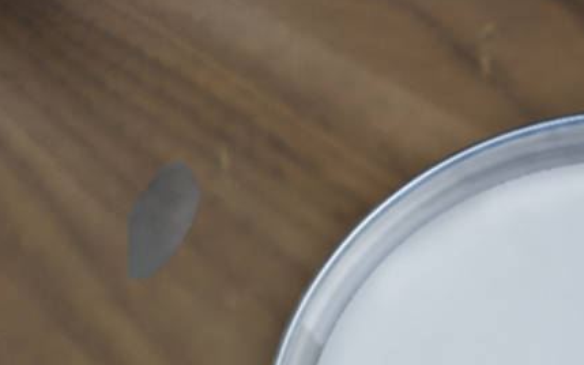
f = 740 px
Q1. What is the distance between the camera and the surface at (223,8) (cm)? Digits only.
A1. 17.6

Q2. please estimate depth for the surface at (204,217)
Measure in cm. Digits only.
A2. 14.0

Q3. Give the depth of the surface at (342,52) relative to the camera. Measure in cm. Digits only.
A3. 15.2

Q4. what depth is the surface at (580,87) at
Measure in cm. Digits only.
A4. 12.4

Q5. How far is the surface at (413,151) from me, looking through this camera (cm)? Digits only.
A5. 13.0

Q6. Give the 3D distance separating the surface at (223,8) and the surface at (580,87). Measure in cm. Digits only.
A6. 8.5

Q7. So how far away from us is the surface at (46,211) in this picture (cm)? Digits only.
A7. 15.8

Q8. what depth is the surface at (232,211) at
Measure in cm. Digits only.
A8. 13.8

